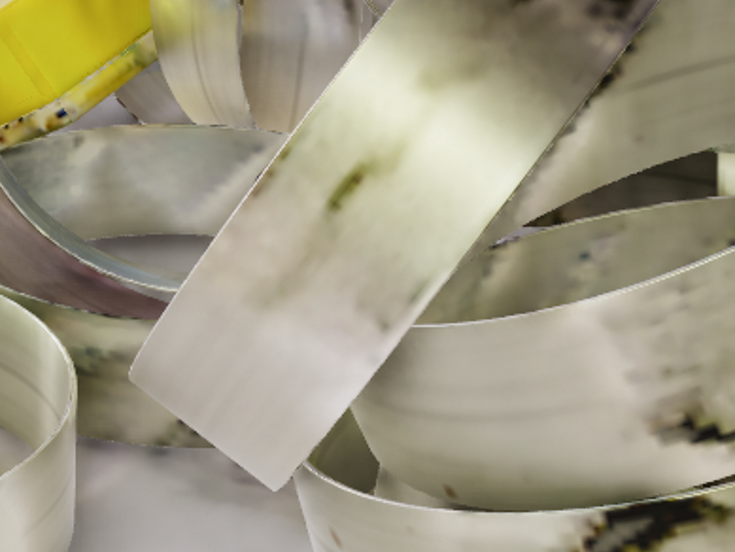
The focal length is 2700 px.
- Can you estimate how far the surface at (254,276) is from the surface at (212,377)? Tell me briefly.
- 0.9 in or so.
- I'd like the distance from the camera to the ring mold at (239,341). Tell me briefly.
- That's 16.2 in.
- The surface at (615,428) is how far from the camera? Tell me briefly.
- Estimated at 15.6 in.
